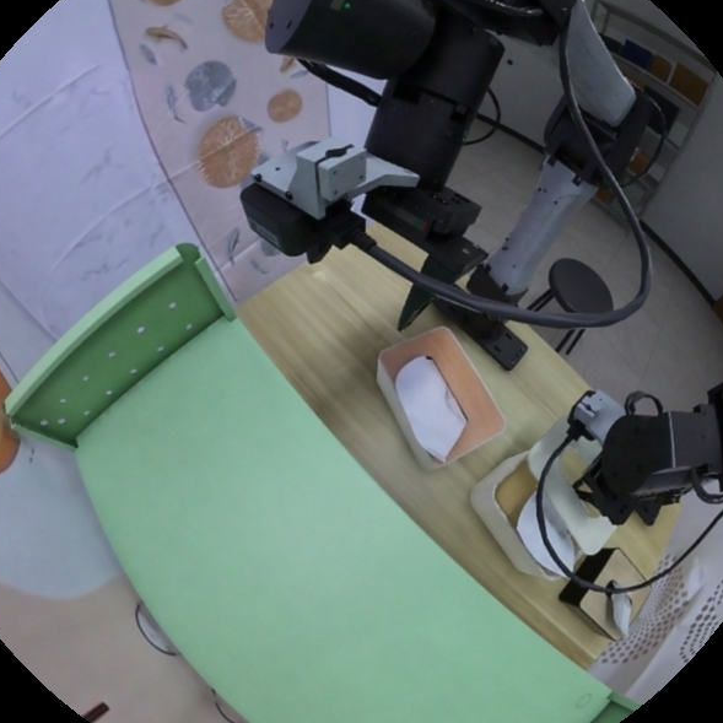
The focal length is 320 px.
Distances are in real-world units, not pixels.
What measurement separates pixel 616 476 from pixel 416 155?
24.6 cm

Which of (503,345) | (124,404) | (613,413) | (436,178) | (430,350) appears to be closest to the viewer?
(436,178)

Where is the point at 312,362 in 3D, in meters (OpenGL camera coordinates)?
(-0.083, -0.002, -0.531)

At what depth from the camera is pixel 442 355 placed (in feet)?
1.459

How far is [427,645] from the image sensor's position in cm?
14.2

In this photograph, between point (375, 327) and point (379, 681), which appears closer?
point (379, 681)

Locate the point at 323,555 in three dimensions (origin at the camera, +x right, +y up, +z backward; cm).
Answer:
(-2.3, -12.1, -17.0)

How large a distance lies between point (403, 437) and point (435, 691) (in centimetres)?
37.0

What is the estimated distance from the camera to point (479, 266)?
42.4 centimetres

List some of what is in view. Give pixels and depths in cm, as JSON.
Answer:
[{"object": "black tissue box", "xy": [573, 593], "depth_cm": 32.3}, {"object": "white tissue", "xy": [435, 433], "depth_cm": 37.8}]

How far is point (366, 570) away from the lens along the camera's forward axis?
0.545 ft

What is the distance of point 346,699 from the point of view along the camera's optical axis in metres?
0.122

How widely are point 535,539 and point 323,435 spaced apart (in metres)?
0.309

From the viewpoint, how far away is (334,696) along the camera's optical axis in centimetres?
12.3

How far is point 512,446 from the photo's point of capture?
1.545 feet

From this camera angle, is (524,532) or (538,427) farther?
(538,427)

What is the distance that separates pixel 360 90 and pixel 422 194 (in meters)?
0.074

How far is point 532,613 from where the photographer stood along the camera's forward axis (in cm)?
34.4
